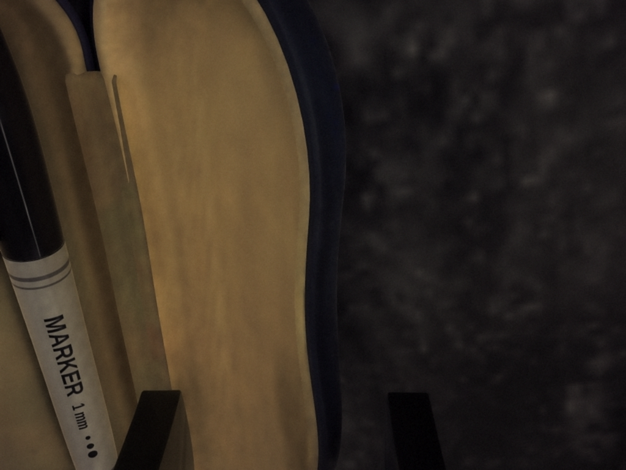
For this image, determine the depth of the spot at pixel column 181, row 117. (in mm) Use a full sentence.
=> The depth of the spot at pixel column 181, row 117 is 116mm.
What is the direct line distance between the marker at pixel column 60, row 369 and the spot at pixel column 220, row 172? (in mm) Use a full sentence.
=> The distance from the marker at pixel column 60, row 369 to the spot at pixel column 220, row 172 is 61mm.
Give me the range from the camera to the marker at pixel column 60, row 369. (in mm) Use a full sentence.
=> The marker at pixel column 60, row 369 lies at roughly 131mm from the camera.
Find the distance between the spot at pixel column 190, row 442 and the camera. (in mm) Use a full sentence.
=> The spot at pixel column 190, row 442 has a depth from the camera of 100mm.
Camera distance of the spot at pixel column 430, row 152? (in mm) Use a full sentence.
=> The spot at pixel column 430, row 152 appears at a camera distance of 122mm.
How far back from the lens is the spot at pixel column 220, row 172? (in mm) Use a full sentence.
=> The range from the camera to the spot at pixel column 220, row 172 is 115mm.
